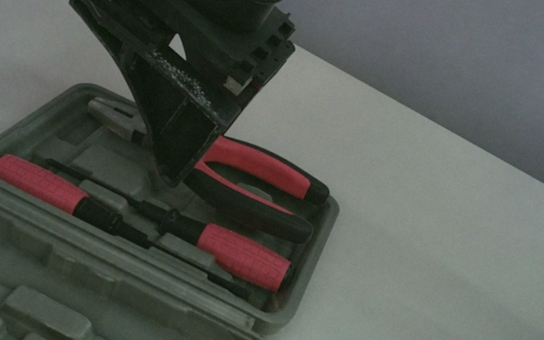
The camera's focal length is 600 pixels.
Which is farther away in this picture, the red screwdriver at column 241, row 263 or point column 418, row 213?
point column 418, row 213
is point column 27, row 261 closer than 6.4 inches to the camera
no
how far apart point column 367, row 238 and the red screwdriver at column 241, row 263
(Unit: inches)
4.6 inches
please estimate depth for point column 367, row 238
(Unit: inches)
16.4 inches
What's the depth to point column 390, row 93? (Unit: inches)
25.6 inches
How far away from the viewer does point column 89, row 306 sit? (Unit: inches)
11.8 inches
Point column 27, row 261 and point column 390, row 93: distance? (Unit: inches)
17.5 inches
